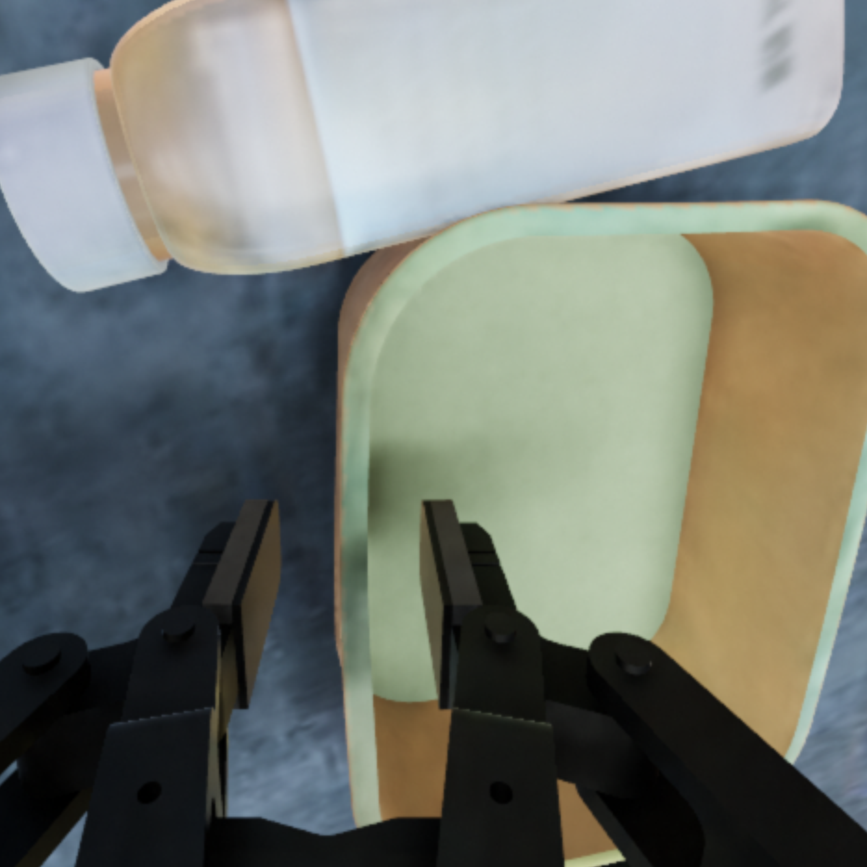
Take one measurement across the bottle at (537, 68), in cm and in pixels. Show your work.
True size ~ 13.3 cm
Edge pixels: (109, 154), (844, 8)
Size in pixels = sqrt((844 - 109)**2 + (154 - 8)**2) = 749 px
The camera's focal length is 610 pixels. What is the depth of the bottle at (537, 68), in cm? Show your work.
Distance from the camera = focal length * true size / size in pixels = 610 * 13.3 / 749 = 10.8 cm
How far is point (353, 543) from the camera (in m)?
0.12
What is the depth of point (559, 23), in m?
0.10
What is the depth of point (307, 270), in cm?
15.5
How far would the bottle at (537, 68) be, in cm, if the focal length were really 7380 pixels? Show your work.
Distance from the camera = focal length * true size / size in pixels = 7380 * 13.3 / 749 = 131.0 cm
